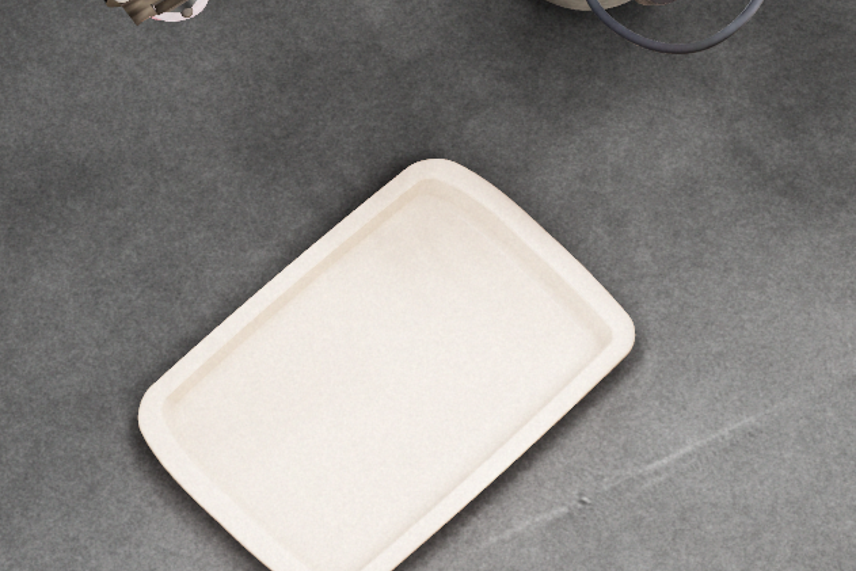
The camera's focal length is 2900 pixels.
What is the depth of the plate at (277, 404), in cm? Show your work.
True size ~ 21.1 cm
Edge pixels: (220, 524), (545, 232)
Size in pixels = sqrt((545 - 220)**2 + (524 - 232)**2) = 437 px
Distance = focal length * true size / size in pixels = 2900 * 21.1 / 437 = 140.0 cm
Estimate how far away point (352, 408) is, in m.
1.34
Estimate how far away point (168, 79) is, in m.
1.43
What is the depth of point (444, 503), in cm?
130.4
